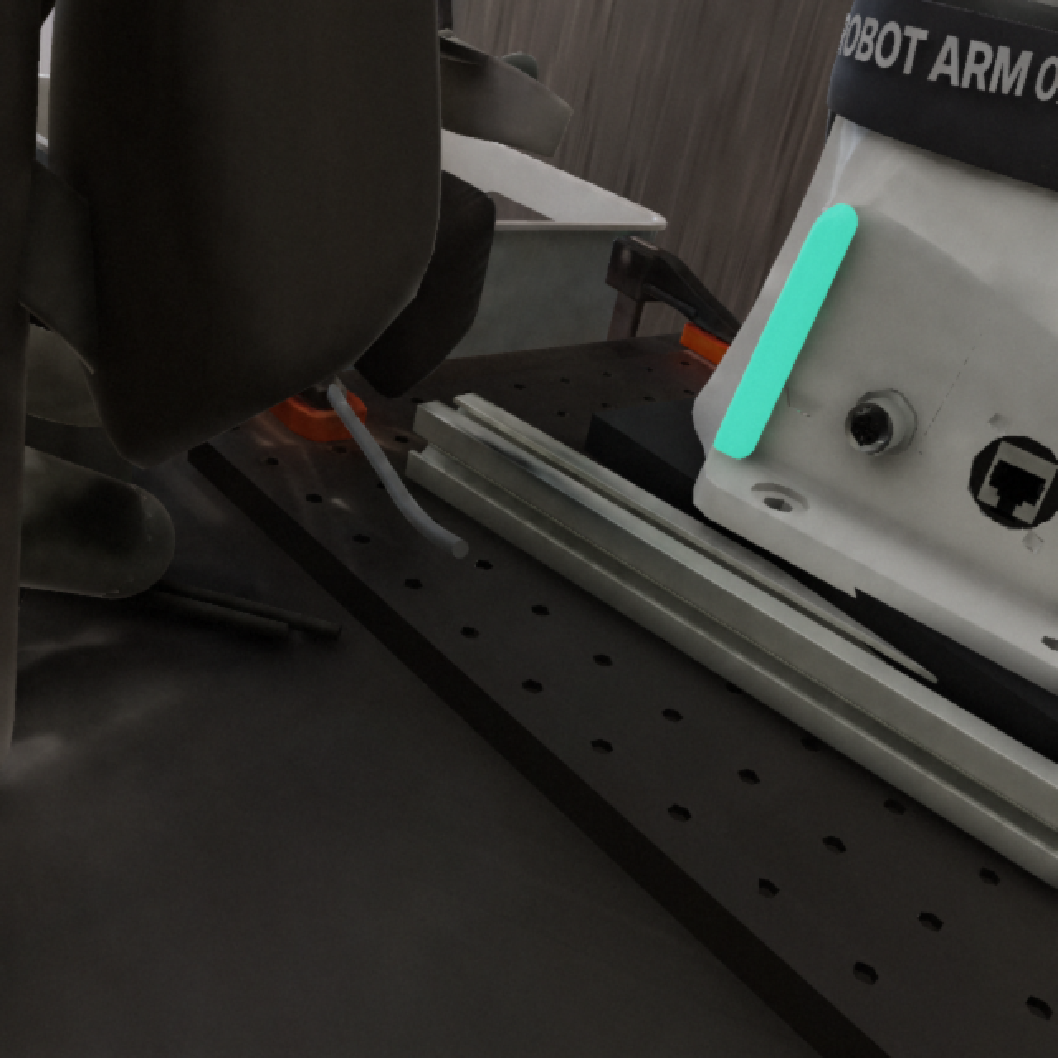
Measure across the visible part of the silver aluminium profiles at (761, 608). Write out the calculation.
Actual size ~ 3.3 cm
Endpoints: (719, 675), (784, 572)
Apparent size = sqrt((784 - 719)**2 + (675 - 572)**2) = 122 px
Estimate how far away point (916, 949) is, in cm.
23.9
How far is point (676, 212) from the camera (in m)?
1.083
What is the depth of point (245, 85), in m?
0.158
